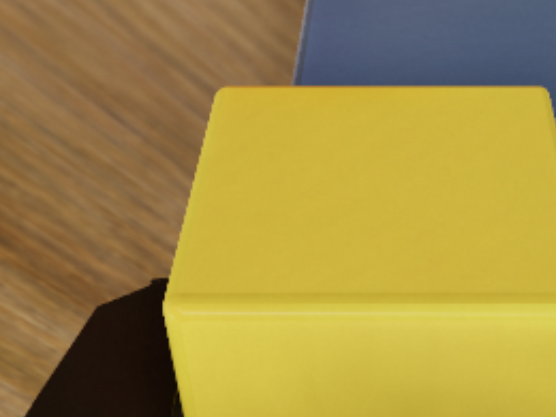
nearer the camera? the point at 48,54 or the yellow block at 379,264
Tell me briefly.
The yellow block at 379,264, by the look of it.
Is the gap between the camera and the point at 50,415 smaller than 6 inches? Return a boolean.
true
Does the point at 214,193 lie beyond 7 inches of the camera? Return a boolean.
false
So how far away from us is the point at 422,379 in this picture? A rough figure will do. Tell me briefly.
Somewhere near 3 inches.
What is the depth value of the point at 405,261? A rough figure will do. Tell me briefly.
That's 3 inches.
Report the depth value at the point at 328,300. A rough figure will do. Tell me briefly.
Roughly 3 inches.
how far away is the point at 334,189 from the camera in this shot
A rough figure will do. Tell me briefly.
Maybe 3 inches.
